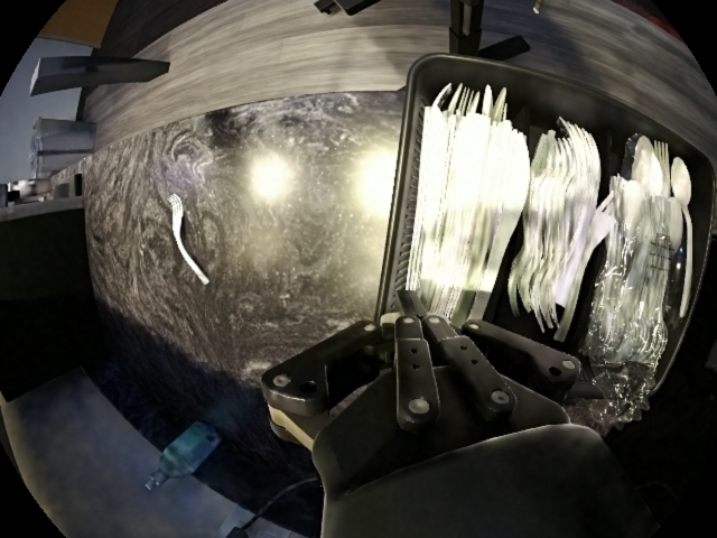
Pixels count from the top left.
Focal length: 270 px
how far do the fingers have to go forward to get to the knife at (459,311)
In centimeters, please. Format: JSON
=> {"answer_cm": 3.7}
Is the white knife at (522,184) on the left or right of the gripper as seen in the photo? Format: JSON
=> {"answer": "right"}
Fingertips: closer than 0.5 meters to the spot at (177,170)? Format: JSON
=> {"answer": true}
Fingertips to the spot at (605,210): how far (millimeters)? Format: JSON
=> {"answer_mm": 184}
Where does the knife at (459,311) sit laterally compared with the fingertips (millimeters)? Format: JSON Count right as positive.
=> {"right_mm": 54}
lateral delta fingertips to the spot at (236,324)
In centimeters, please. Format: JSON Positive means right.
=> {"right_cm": -19.4}
